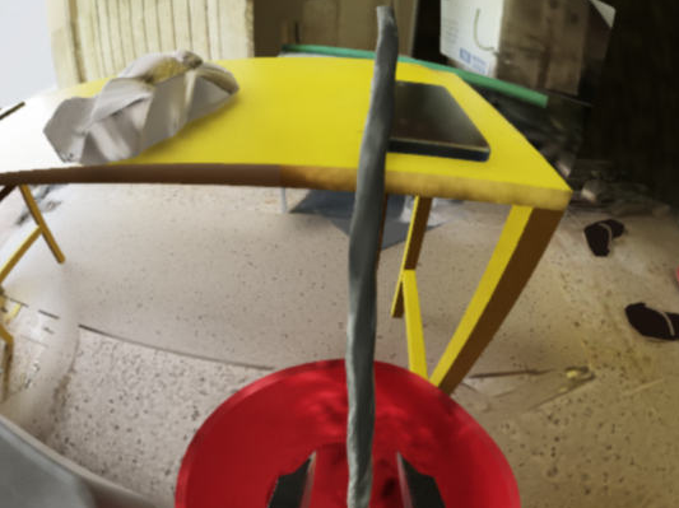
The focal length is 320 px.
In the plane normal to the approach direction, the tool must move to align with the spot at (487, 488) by 139 mm to the right and 148 mm down.
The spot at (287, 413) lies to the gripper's left.
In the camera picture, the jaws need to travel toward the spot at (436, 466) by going down.
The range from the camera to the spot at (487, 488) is 245 mm.
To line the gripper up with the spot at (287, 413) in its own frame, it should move 87 mm to the left and 94 mm down.
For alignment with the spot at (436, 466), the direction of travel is right.
